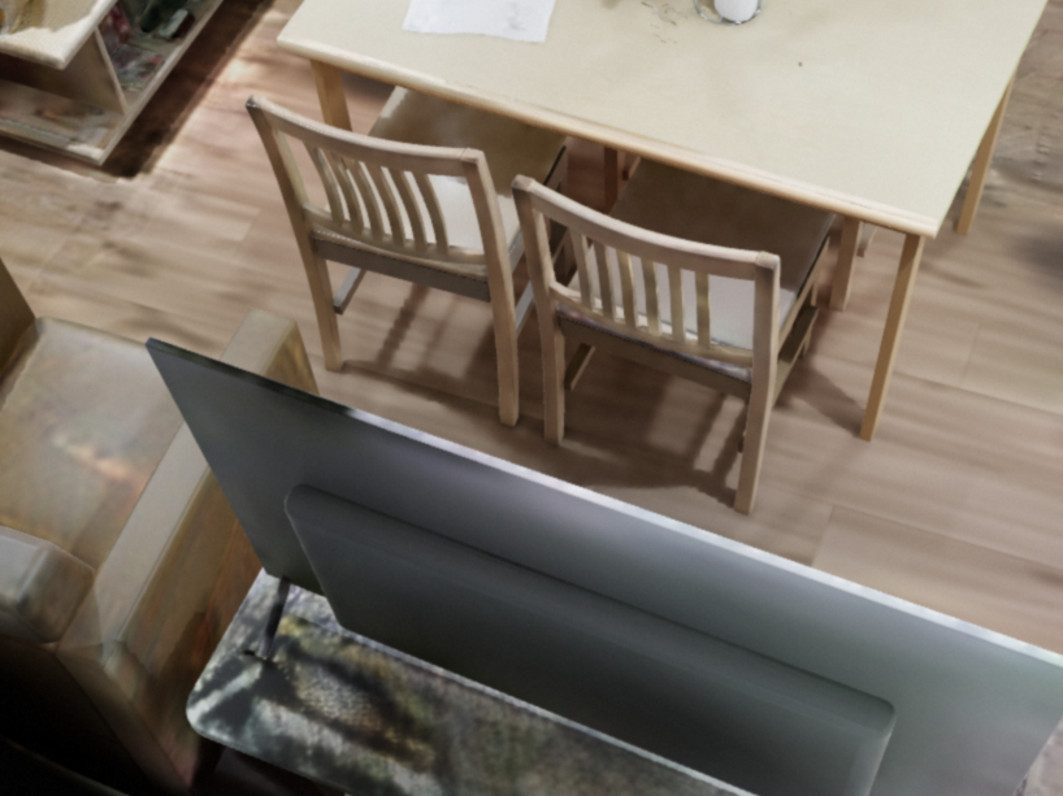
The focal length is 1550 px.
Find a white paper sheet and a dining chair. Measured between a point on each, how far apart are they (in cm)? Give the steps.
White paper sheet: pixel (458, 9), depth ~ 300.2 cm
Dining chair: pixel (456, 174), depth ~ 273.1 cm
Offset in the image plane ~ 38.6 cm
Depth offset = 300.2 - 273.1 = 27.1 cm
Total distance = sqrt(offset in the image plane**2 + depth offset**2) = sqrt(38.6**2 + 27.1**2) = 47.2 cm
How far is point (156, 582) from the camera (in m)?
2.591
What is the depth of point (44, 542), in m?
2.463
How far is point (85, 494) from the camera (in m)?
2.971
